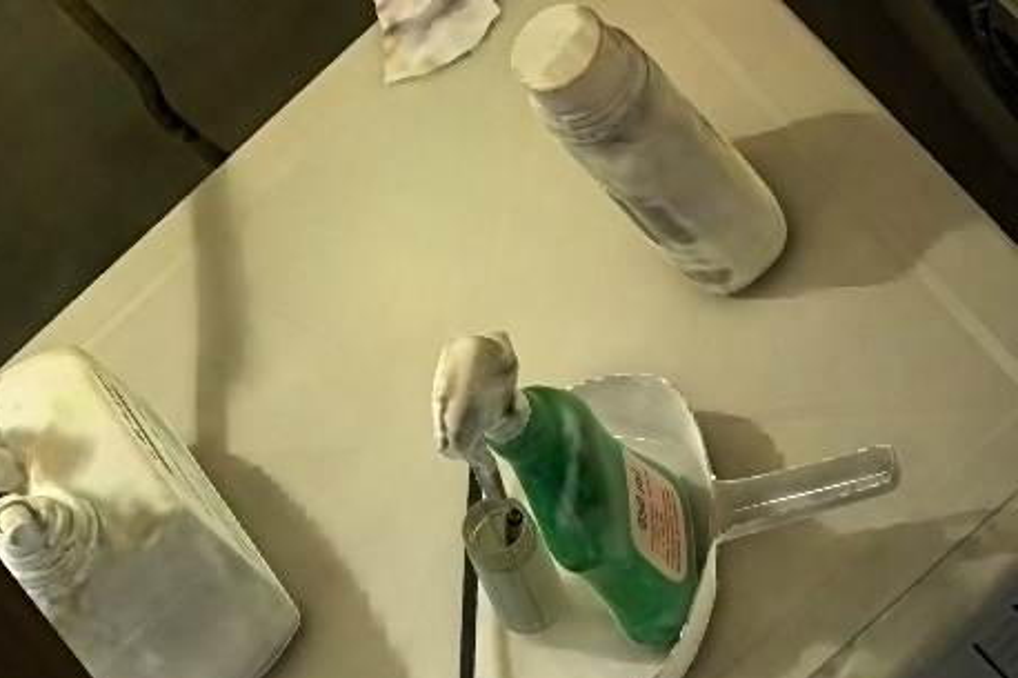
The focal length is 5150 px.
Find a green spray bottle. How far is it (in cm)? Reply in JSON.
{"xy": [585, 510], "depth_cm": 304.7}
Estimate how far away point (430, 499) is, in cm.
328.6
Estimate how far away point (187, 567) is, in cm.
317.7
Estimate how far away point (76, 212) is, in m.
3.859
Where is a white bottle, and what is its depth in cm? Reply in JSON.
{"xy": [699, 185], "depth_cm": 314.1}
